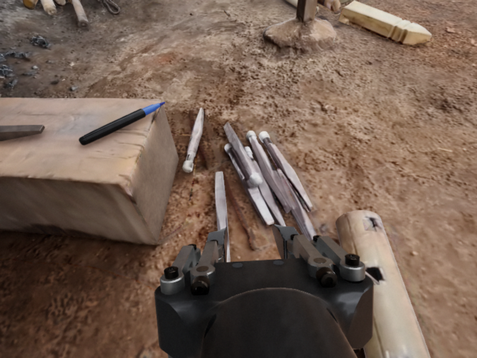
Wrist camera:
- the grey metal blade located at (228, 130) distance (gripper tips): 39.4 centimeters
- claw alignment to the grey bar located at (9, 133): 33.7 centimeters left; 8.5 centimeters up
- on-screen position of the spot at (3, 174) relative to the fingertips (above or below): above
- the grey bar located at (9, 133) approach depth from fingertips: 18.5 centimeters
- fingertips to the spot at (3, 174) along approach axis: 13.5 centimeters
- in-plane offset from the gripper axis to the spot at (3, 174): 31.1 centimeters left; 3.1 centimeters up
